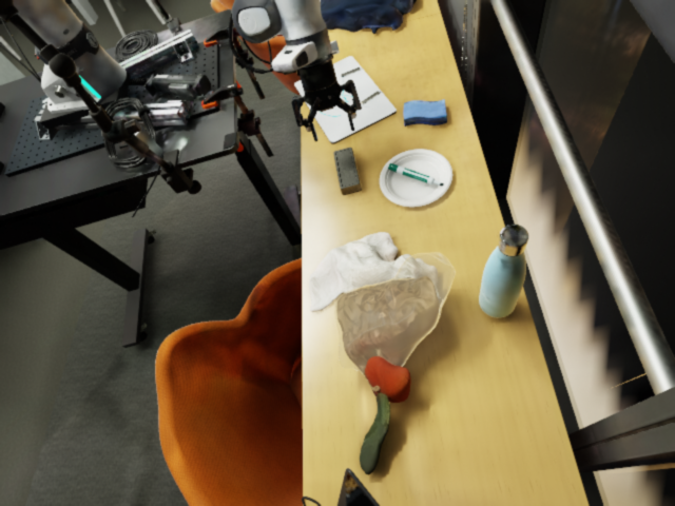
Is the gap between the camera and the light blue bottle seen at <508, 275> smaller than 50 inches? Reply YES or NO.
YES
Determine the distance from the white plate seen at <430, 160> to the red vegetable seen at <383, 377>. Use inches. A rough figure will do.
Approx. 22 inches
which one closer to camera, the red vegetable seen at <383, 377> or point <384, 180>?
The red vegetable seen at <383, 377>
